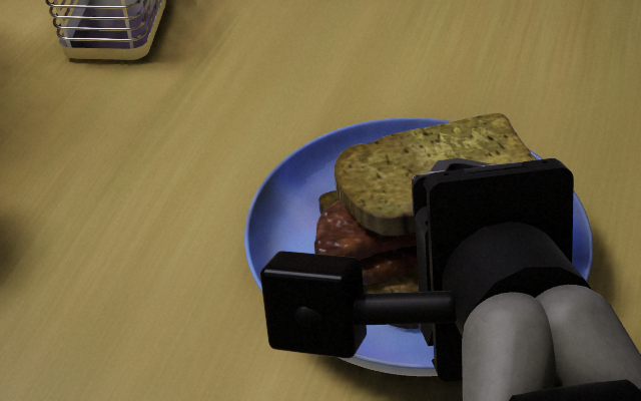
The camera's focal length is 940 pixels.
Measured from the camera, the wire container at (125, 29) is 736 mm away.
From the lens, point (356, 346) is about 415 mm away.
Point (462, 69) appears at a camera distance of 744 mm.
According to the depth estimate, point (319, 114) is 708 mm from the camera.
